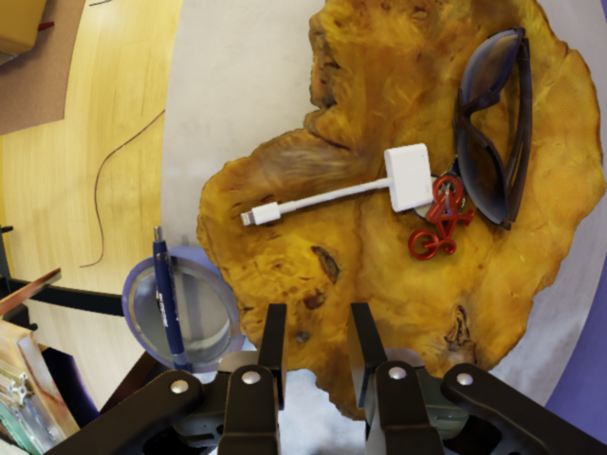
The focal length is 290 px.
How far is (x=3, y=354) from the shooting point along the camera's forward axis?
0.200 meters

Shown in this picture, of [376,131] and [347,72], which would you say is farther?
[376,131]

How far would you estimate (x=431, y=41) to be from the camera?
141 mm

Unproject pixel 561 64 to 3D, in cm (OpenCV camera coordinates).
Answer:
(18.5, -11.7, 12.7)

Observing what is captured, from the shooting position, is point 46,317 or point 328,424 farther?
point 46,317

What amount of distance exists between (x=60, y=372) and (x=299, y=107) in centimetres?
43.5

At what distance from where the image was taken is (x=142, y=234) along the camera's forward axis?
3.180 feet

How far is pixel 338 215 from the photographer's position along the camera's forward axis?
0.172 metres

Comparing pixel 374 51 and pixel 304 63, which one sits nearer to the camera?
pixel 374 51

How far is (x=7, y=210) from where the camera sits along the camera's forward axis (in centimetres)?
94.6

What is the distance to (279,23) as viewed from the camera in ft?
0.541

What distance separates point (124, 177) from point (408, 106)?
3.469 ft

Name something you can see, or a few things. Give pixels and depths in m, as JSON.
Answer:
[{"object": "black sunglasses", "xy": [477, 155], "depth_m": 0.143}, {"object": "white adapter", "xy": [411, 181], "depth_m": 0.163}, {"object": "dark pen", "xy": [167, 307], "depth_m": 0.168}]

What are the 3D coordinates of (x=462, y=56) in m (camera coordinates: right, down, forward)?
(0.103, -0.111, 0.147)

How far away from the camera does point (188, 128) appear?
0.180 m

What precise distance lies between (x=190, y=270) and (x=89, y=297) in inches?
42.28

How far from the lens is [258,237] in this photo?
0.156 metres

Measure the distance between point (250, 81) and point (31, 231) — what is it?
4.916 ft
